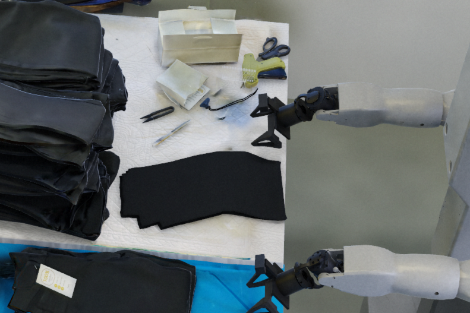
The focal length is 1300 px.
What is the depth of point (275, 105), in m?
3.406
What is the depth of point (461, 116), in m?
3.014
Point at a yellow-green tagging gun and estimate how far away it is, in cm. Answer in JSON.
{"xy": [250, 69], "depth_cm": 373.0}
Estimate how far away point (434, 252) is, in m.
3.527
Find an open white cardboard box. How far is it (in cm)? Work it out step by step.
Location: (173, 39)
Endpoints: (157, 37), (236, 31)
Size in the image = √((236 - 157)² + (37 - 31)²) = 79 px
Real size ≈ 22.9 cm
Depth = focal length × real size / size in the image = 1300 × 22.9 / 79 = 376.8 cm
